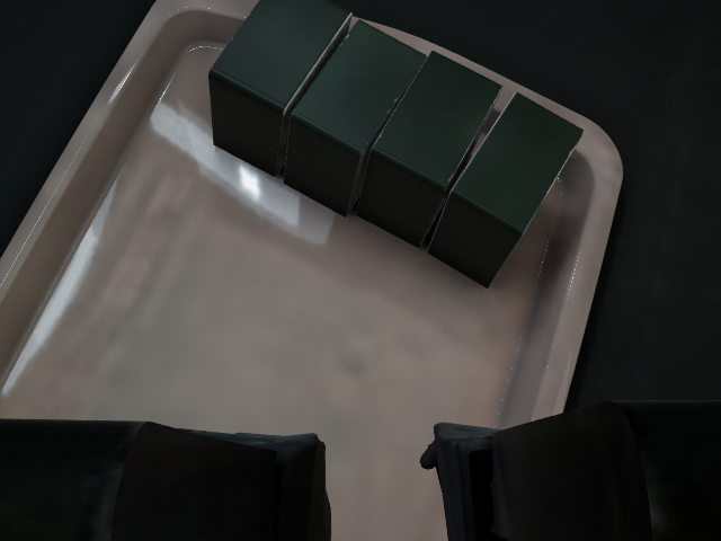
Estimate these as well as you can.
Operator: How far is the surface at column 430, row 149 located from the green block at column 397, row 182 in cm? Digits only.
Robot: 1.3
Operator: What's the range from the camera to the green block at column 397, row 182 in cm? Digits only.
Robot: 26.9
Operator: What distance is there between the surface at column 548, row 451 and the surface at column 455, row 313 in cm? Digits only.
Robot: 21.9
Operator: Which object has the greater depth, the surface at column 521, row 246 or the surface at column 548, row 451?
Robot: surface at column 521, row 246
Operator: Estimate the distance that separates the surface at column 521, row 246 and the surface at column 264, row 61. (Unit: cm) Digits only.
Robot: 9.2
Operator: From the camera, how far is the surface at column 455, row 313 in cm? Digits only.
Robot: 28.7
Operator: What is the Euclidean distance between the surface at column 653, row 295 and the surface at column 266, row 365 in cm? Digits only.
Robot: 11.6
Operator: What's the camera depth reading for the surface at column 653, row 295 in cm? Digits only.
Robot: 30.1
